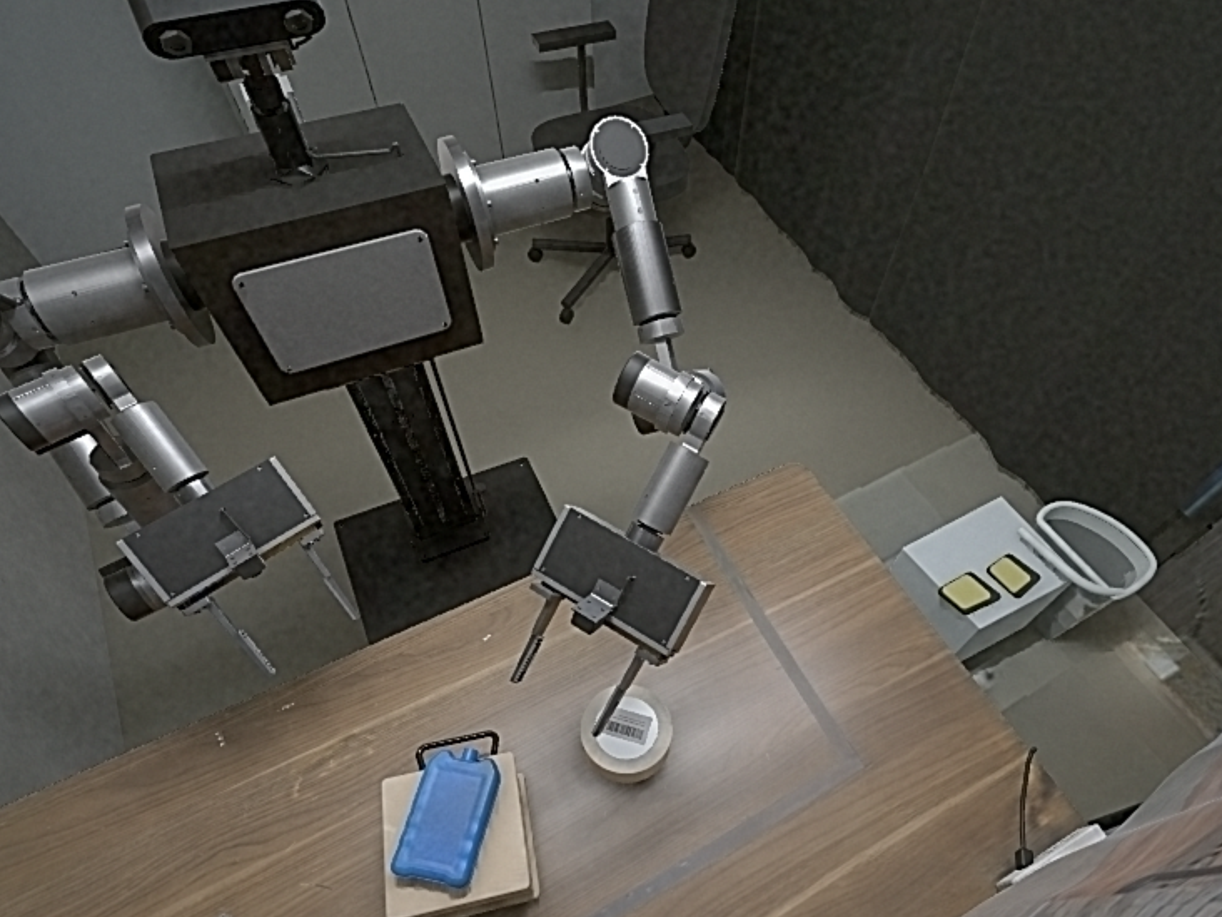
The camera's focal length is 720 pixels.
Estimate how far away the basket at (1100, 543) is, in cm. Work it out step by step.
True size ≈ 28.5 cm
Edges: (1045, 506), (1102, 607)
Size in the image = √((1102 - 1045)² + (607 - 506)²) = 116 px
Depth = focal length · true size / size in the image = 720 · 28.5 / 116 = 176.9 cm
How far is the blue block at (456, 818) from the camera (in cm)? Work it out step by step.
True size ≈ 8.6 cm
Edges: (411, 805), (487, 827)
Size in the image = √((487 - 411)² + (827 - 805)²) = 79 px
Depth = focal length · true size / size in the image = 720 · 8.6 / 79 = 78.4 cm
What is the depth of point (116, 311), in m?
0.794
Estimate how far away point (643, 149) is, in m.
0.907
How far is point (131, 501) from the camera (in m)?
0.767
